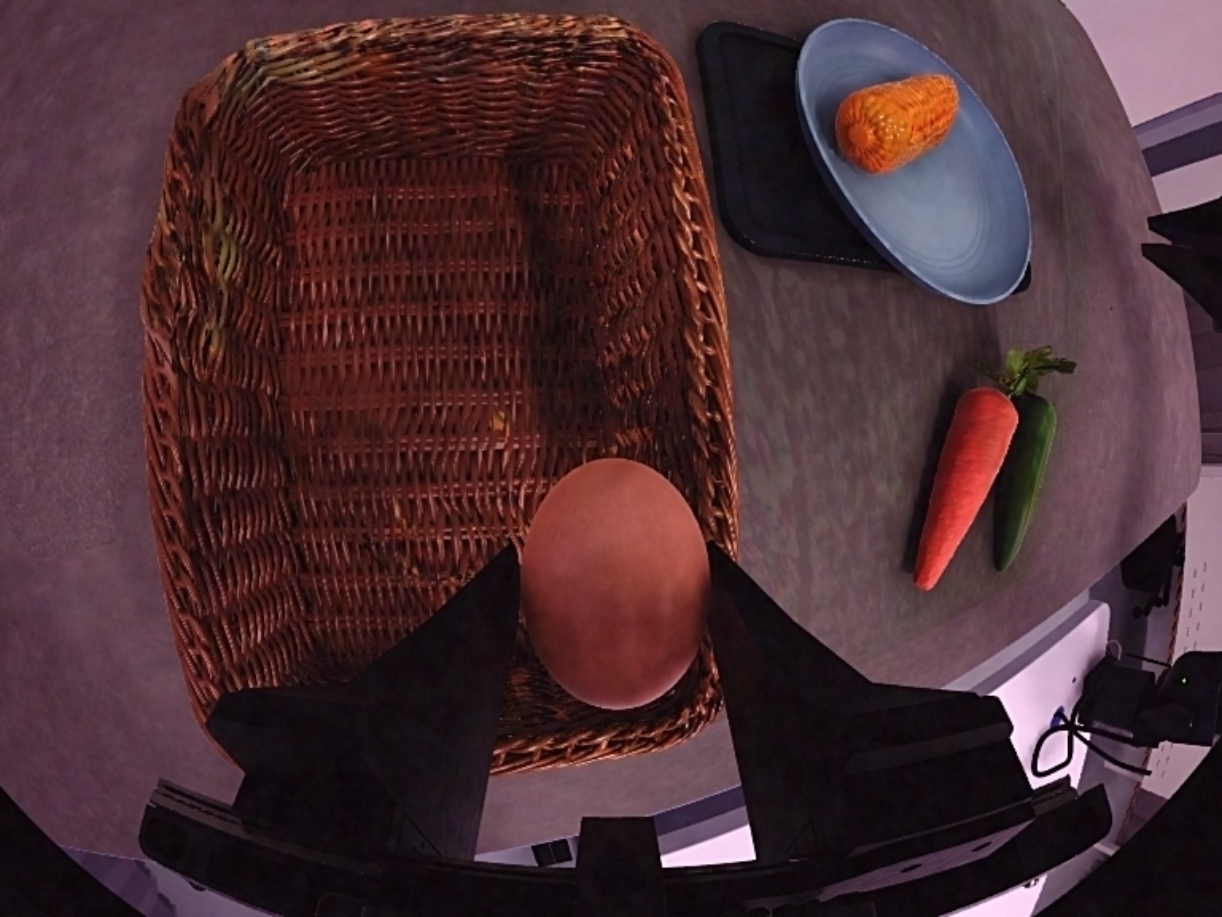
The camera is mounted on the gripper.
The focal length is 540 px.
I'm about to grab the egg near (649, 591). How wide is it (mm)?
41mm
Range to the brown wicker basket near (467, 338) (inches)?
8.3in
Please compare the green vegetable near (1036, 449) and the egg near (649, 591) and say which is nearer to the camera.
The egg
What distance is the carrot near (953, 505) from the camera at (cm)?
25.7cm
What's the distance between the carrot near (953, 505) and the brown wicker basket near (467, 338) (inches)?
10.4in
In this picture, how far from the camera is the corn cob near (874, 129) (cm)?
21.5cm
